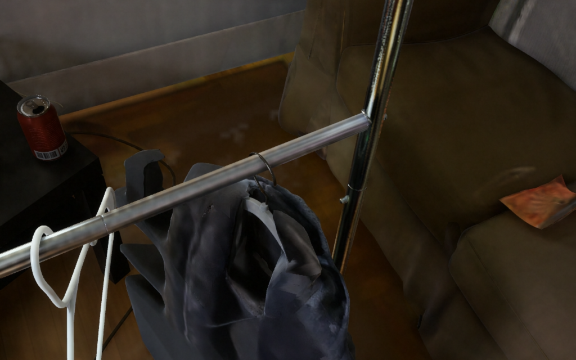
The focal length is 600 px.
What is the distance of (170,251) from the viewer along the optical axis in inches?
31.56

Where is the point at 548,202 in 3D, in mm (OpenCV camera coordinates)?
(469, 40, 1075)

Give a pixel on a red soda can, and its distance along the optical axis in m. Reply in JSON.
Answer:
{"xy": [52, 147], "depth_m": 1.104}

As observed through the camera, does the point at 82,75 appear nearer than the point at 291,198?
No

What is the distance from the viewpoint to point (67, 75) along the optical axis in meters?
1.698

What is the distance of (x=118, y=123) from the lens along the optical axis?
1.783 meters

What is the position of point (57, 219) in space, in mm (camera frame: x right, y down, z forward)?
(-517, 89, 1335)

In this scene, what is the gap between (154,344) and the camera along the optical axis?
119.8 centimetres

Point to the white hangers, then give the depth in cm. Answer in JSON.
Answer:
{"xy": [37, 274], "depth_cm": 52.5}

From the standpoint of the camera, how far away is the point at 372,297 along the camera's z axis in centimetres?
147.6

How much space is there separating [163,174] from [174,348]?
2.410 feet

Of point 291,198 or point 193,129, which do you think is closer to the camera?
point 291,198

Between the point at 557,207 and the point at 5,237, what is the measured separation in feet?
3.215

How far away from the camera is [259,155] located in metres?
0.615

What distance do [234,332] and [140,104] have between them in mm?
1230

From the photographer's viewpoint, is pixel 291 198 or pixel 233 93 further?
pixel 233 93

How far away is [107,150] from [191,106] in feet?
0.963

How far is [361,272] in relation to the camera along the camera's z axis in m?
1.519

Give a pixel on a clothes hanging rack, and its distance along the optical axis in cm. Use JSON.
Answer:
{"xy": [377, 90], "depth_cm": 62.7}

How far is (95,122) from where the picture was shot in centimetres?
178.0
